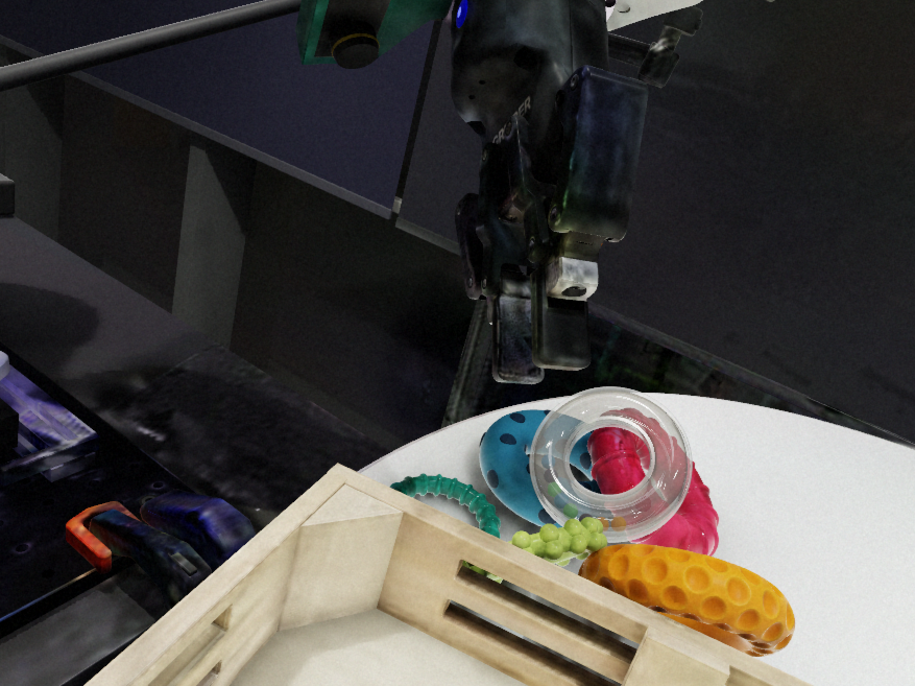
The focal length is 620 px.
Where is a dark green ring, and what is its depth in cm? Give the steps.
Position in the image: (461, 495)
Edge pixels: (409, 476), (498, 517)
Span in the image = sqrt((498 - 409)**2 + (517 - 476)**2) = 98 px
Actual span ~ 5.2 cm
Depth = focal length * actual span / span in the image = 620 * 5.2 / 98 = 32.9 cm
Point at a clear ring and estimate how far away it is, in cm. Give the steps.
Position in the image: (636, 517)
Edge pixels: (534, 436), (688, 489)
Span in the image = sqrt((688 - 534)**2 + (489 - 436)**2) = 163 px
Actual span ~ 8.2 cm
Depth = focal length * actual span / span in the image = 620 * 8.2 / 163 = 31.2 cm
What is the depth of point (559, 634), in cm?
23.8
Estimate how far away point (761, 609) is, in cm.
22.8
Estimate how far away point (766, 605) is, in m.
0.232
